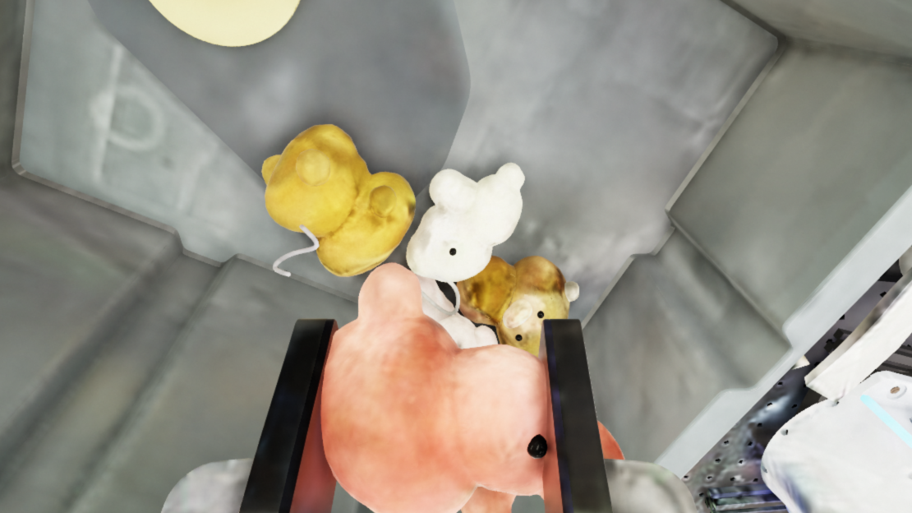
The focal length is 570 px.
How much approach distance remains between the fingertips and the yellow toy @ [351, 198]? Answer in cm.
14.3 cm.
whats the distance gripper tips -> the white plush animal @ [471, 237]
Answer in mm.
157 mm.
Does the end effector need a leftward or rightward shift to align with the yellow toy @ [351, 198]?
Left.
